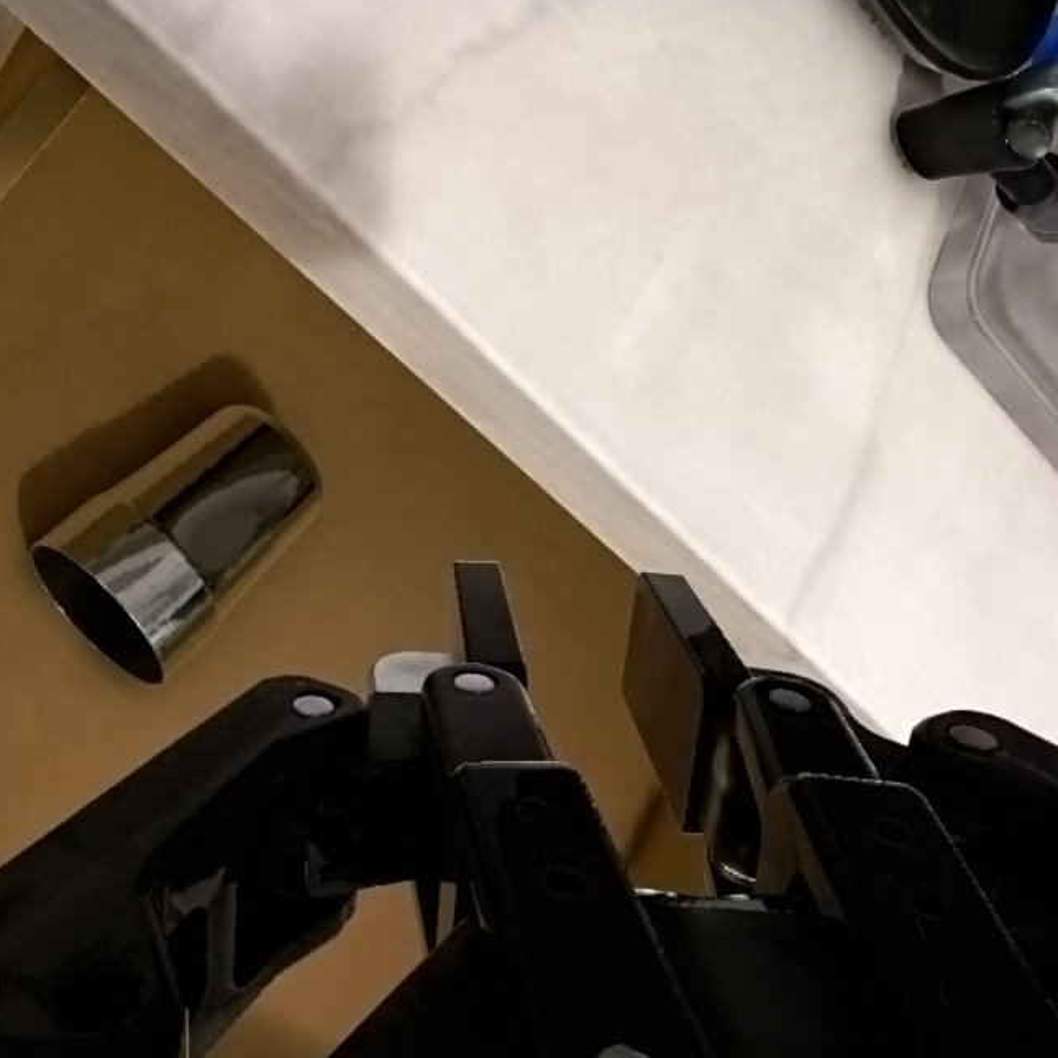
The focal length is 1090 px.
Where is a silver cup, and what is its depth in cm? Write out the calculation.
Position in the image: (210, 537)
Edge pixels: (78, 632), (285, 426)
Apparent size = sqrt((285 - 78)^2 + (632 - 426)^2) = 292 px
Real size: about 11.4 cm
Depth = focal length * real size / apparent size = 1090 * 11.4 / 292 = 42.6 cm
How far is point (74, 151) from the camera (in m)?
0.439
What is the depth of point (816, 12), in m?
0.370
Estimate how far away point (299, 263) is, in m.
0.297
